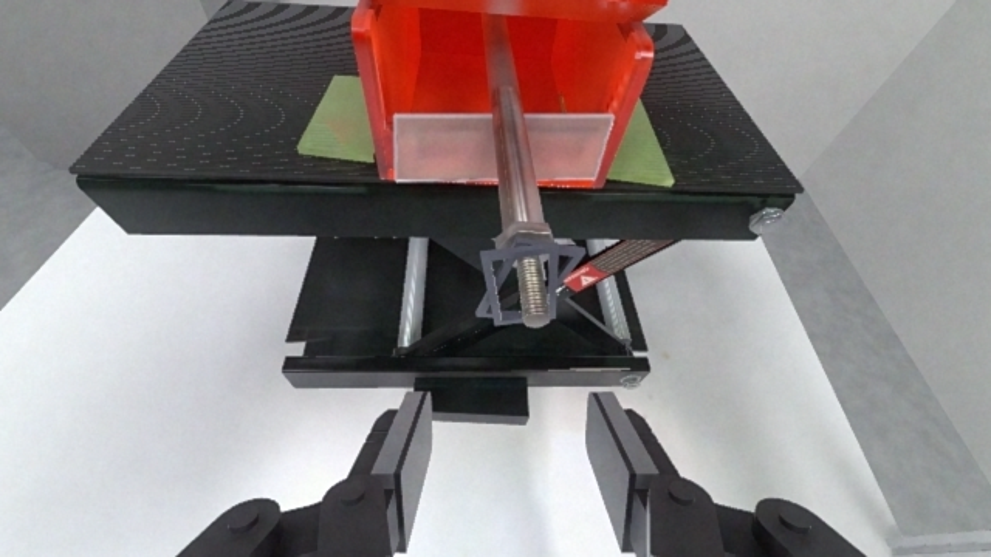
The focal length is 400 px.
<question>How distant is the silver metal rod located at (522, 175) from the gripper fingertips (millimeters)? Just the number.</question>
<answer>78</answer>
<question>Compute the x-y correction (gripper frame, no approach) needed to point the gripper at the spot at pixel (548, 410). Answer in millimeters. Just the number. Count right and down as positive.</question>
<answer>[52, 170]</answer>
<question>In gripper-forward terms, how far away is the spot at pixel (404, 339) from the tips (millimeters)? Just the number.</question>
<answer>286</answer>
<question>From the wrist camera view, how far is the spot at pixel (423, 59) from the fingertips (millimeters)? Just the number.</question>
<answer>262</answer>
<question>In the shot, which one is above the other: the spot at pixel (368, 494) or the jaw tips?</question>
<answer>the jaw tips</answer>
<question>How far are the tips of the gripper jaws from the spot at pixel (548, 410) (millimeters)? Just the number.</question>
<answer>322</answer>
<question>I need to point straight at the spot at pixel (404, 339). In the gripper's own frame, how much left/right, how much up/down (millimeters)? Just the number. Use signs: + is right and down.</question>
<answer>[-100, 97]</answer>
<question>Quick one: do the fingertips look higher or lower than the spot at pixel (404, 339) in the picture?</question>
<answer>lower</answer>
